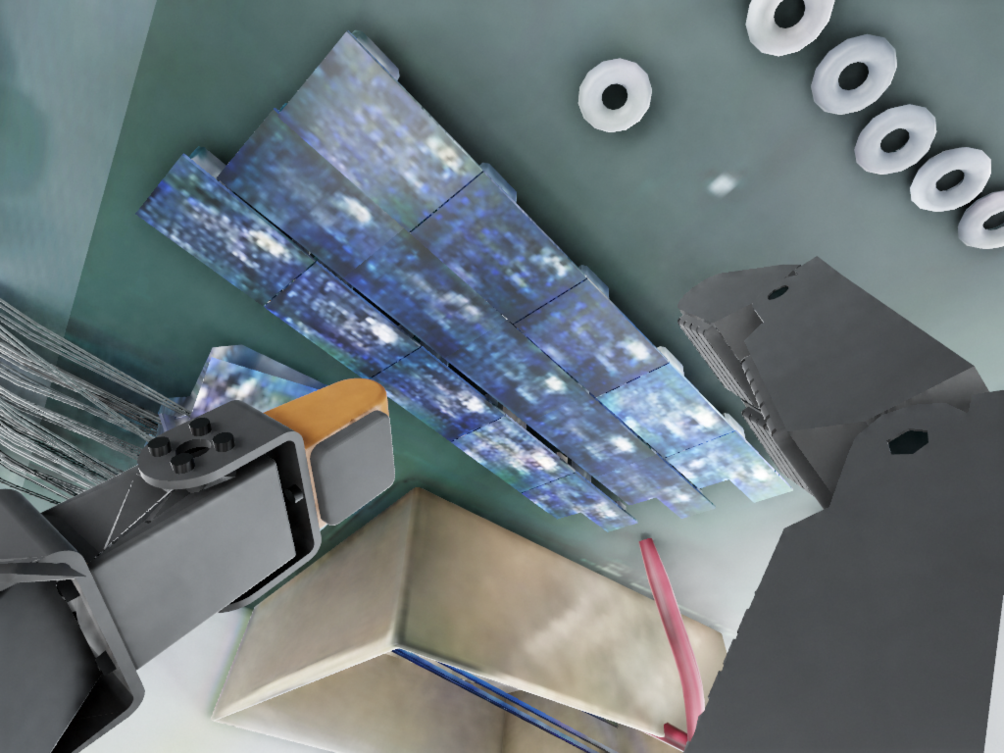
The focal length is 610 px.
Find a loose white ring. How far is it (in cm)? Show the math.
Pixel: (595, 87)
Opposite edges: (589, 70), (639, 120)
Apparent size = √((639 − 589)² + (120 − 70)²) = 71 px
Physical size ≈ 1.6 cm
Distance from the camera = focal length × physical size / apparent size = 610 × 1.6 / 71 = 13.7 cm
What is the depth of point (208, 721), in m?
0.365
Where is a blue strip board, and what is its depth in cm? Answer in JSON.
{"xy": [368, 120], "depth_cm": 14.0}
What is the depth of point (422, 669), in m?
0.450
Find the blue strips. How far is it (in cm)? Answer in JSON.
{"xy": [363, 233], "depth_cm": 16.3}
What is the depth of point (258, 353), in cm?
22.2
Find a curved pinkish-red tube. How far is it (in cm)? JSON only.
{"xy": [666, 600], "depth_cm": 27.4}
